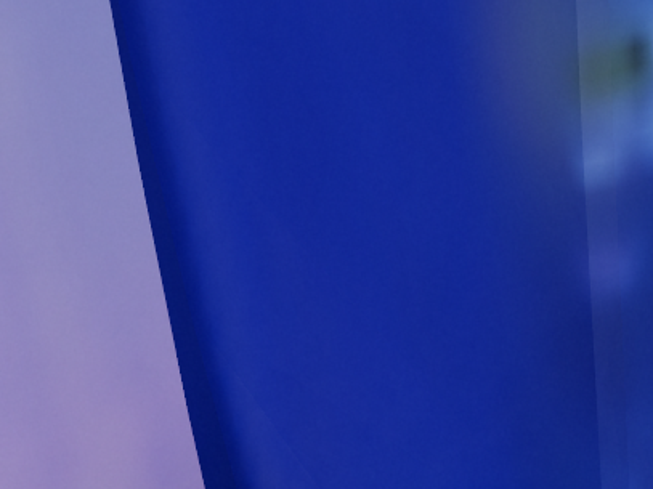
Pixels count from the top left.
Can you tell if pixel 191,351 is closer to the camera than pixel 592,270? Yes or no? -> No.
Pixel 302,143 — depth? No need to be exact. -> 17 cm.
Estimate the true distance between pixel 408,193 and pixel 592,270. No need to be exact. -> 3 cm.
Pixel 206,379 vs pixel 382,196: is the first one nearer the camera? Yes or no? -> No.
Tell me how far it is between pixel 475,266 and pixel 206,379. No need to be exact. -> 12 cm.
Pixel 475,266 is how far from the camera? No need to be exact. -> 14 cm.
